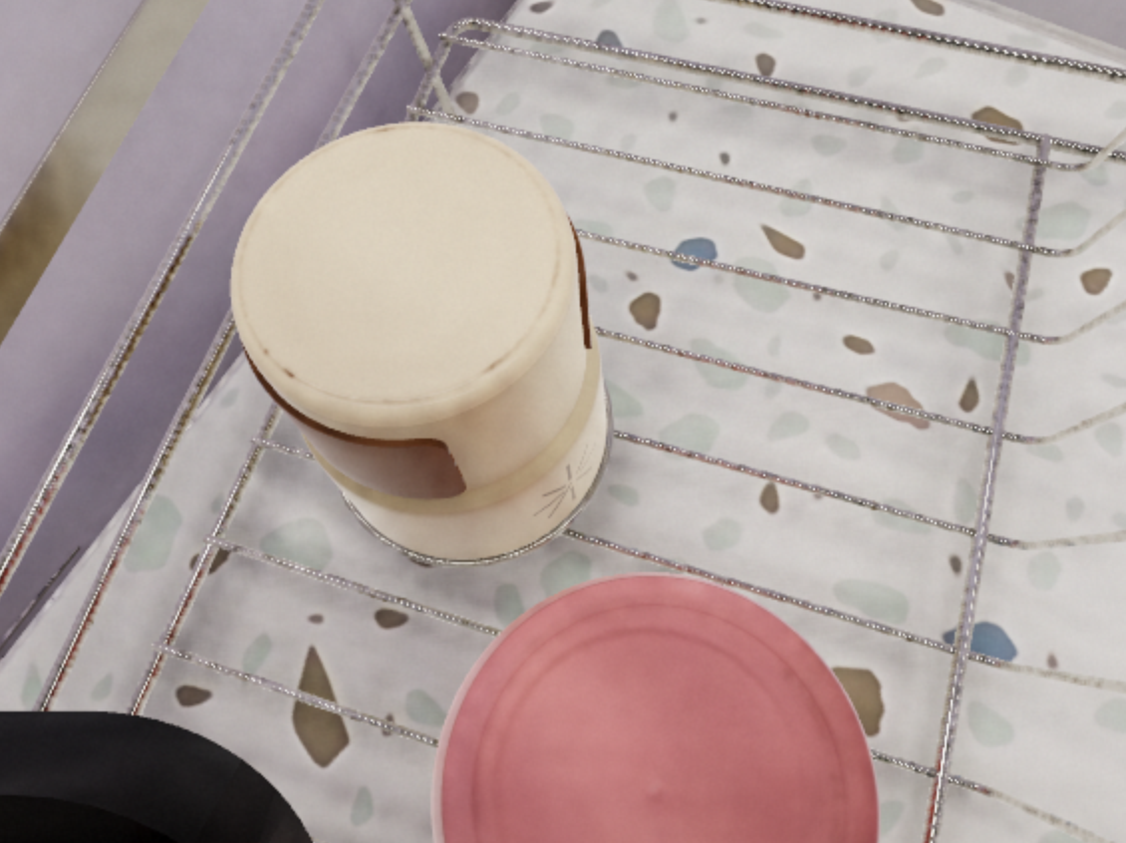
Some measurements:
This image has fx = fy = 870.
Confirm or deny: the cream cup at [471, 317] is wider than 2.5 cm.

yes

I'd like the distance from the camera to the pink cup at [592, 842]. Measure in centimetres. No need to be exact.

10 cm

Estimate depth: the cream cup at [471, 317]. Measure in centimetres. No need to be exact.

15 cm

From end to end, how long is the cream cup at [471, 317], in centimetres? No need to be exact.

11 cm

